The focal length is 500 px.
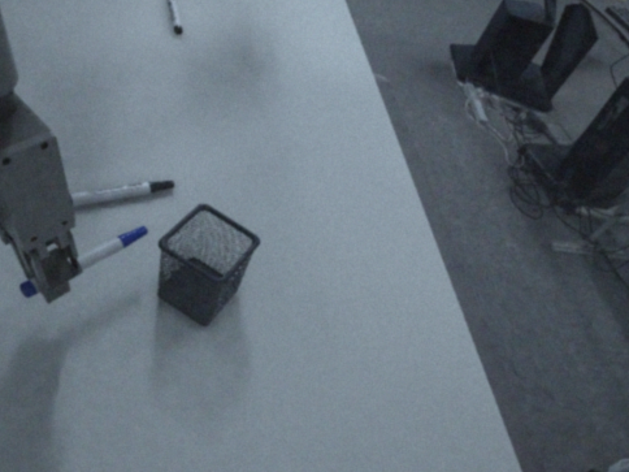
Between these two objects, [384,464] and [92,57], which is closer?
[384,464]

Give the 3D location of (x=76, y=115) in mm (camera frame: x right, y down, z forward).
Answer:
(-332, -168, 686)

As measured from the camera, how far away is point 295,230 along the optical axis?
678mm

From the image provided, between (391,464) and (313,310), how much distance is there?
19.0cm

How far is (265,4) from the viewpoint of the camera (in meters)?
1.070

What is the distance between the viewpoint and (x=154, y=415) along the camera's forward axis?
46.9cm

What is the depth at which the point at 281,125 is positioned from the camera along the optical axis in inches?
32.19

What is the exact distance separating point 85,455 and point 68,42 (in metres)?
0.639

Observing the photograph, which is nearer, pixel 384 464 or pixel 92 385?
pixel 92 385

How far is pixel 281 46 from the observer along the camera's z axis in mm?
980

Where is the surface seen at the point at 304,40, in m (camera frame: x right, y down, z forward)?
(-0.020, -0.399, 1.022)

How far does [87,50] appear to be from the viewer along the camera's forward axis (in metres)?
0.785

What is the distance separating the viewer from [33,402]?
0.443 meters

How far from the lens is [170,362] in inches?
19.96

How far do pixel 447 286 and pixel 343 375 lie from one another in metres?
0.225

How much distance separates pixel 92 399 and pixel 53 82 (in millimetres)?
483

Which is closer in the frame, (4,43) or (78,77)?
(4,43)
